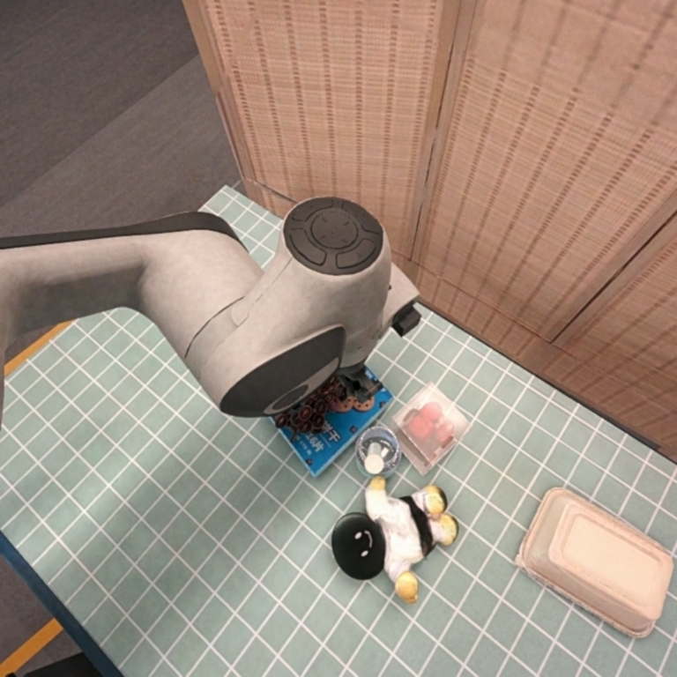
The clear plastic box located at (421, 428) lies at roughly 60.2 centimeters from the camera.
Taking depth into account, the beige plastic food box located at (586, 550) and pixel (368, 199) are 95.9 centimeters apart.
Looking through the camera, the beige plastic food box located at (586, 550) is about 57.7 centimeters away.
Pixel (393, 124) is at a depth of 100.2 centimeters.
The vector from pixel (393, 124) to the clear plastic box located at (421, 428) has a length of 72.2 centimeters.
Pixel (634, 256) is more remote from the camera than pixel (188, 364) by 57.4 centimeters.
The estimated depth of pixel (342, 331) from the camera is 33.3 centimeters.
